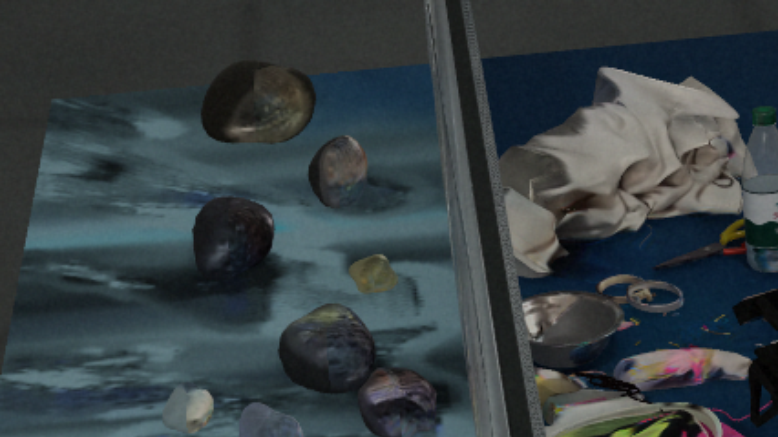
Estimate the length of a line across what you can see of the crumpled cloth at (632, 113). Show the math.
Real size ≈ 31.3 cm
Edges: (502, 155), (710, 89)
Size in the image = √((710 − 502)² + (155 − 89)²) = 218 px
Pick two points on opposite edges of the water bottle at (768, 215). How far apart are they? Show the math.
Real size ≈ 20.5 cm
Edges: (762, 126), (772, 272)
Size in the image = √((772 − 762)² + (272 − 126)²) = 146 px
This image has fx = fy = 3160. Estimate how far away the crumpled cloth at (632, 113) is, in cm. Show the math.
Depth = focal length × real size ÷ size in the image = 3160 × 31.3 ÷ 218 = 453.7 cm
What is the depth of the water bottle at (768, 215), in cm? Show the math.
Depth = focal length × real size ÷ size in the image = 3160 × 20.5 ÷ 146 = 443.7 cm
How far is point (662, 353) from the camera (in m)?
4.051
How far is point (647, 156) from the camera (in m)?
4.456
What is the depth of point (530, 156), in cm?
450.3
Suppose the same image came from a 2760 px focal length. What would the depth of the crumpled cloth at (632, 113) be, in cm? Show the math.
Depth = focal length × real size ÷ size in the image = 2760 × 31.3 ÷ 218 = 396.3 cm
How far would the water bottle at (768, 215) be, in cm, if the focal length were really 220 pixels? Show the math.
Depth = focal length × real size ÷ size in the image = 220 × 20.5 ÷ 146 = 30.9 cm
